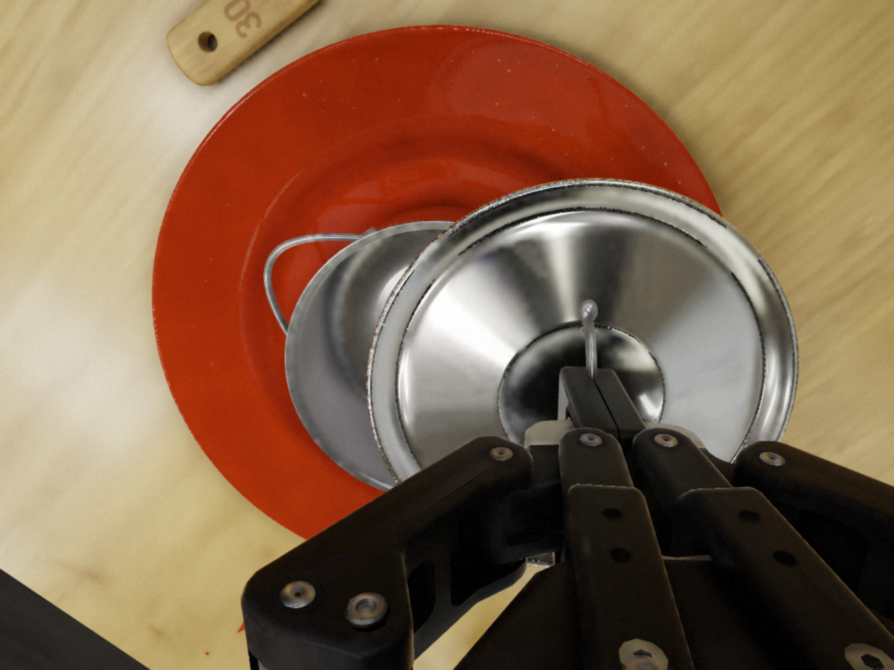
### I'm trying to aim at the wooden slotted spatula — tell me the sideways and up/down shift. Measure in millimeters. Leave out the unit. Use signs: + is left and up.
[+123, +98]

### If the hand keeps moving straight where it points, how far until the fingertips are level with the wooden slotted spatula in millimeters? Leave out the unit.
121

